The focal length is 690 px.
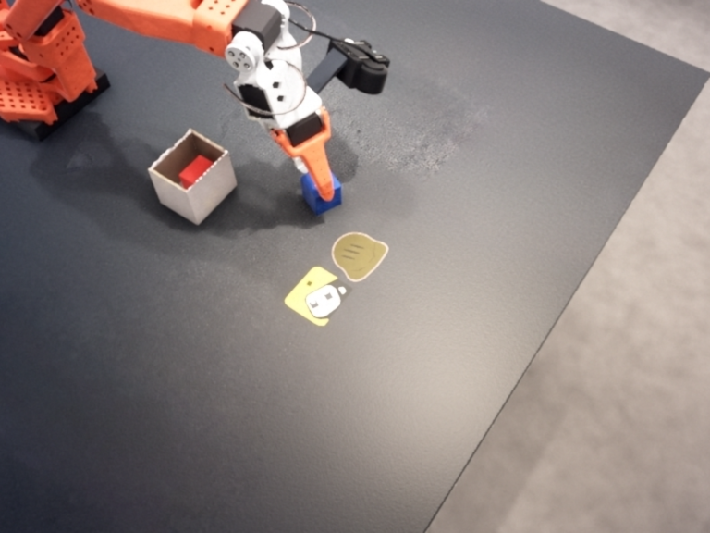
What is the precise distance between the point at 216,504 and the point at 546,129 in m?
0.492

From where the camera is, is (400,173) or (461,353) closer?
(461,353)

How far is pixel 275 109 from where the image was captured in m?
0.552

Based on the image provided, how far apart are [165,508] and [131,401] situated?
9.5cm

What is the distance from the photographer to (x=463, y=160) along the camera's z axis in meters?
0.705

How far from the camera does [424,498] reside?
1.742ft

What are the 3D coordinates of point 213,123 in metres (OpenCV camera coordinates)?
(-0.151, -0.152, 0.732)

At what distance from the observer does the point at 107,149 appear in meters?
0.713

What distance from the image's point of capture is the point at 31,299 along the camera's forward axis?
0.622m

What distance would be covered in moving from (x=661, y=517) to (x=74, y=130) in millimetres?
1142

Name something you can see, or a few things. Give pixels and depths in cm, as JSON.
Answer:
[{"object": "box", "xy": [210, 193], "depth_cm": 65.6}]

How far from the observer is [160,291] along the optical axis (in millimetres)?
625

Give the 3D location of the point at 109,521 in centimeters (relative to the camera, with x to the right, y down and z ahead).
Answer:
(-18.6, 19.3, 52.2)

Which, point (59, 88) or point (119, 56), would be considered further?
point (119, 56)

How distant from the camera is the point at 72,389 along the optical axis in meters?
0.577

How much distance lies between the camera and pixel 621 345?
139.9 cm

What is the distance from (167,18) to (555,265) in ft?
1.298

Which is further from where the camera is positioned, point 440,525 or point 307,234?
point 440,525
